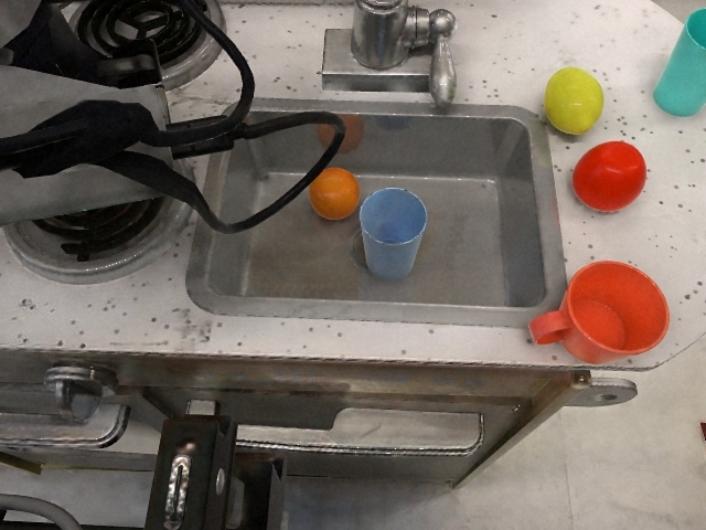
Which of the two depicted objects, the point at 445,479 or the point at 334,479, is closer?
the point at 445,479

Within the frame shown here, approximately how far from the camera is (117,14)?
0.498 meters

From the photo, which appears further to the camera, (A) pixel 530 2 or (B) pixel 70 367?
(A) pixel 530 2

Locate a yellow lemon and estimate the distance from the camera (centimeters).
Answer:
(578,109), 42.0 centimeters

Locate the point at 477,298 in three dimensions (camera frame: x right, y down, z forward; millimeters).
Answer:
(97, 26, 462)

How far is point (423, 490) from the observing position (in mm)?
867

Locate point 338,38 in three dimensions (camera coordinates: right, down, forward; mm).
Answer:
(-12, -183, 478)

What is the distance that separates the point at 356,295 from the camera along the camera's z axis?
465 mm

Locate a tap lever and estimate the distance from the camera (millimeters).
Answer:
(434, 27), 441 millimeters

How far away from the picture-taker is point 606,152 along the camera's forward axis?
1.301ft

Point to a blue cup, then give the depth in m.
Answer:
(399, 212), 0.454 m

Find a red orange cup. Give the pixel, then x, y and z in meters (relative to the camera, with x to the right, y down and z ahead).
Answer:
[609,325], at (0.163, 0.038, 0.376)

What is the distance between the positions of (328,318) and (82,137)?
0.232 meters

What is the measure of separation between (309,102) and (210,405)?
26.0 centimetres

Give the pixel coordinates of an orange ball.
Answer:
(335,198)

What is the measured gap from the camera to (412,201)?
0.436m

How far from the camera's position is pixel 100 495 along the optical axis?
869 mm

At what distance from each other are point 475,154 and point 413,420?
22.5cm

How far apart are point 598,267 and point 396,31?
0.222 metres

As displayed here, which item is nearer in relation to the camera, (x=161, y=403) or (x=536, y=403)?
(x=536, y=403)

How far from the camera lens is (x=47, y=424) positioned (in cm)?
48.3

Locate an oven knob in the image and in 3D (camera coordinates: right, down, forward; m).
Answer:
(82, 398), at (-0.190, 0.093, 0.414)

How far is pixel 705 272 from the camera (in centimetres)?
39.6
